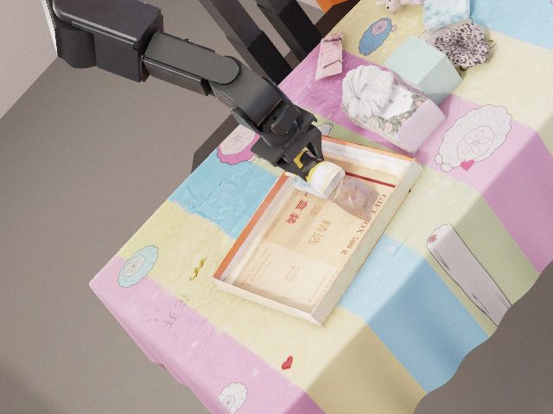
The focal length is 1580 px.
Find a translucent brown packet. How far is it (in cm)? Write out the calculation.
Pixel: (359, 207)
Edge pixels: (337, 187), (372, 206)
Apparent span = √((372 - 337)² + (206 - 187)²) = 40 px
Physical span ≈ 6.3 cm
Distance = focal length · physical span / apparent span = 1580 · 6.3 / 40 = 248.8 cm
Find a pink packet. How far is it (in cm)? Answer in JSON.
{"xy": [327, 47], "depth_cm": 276.9}
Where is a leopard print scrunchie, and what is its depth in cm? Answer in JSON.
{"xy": [445, 44], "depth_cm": 259.4}
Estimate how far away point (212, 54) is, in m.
2.424
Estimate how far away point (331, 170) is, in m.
2.509
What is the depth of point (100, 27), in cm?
242.7
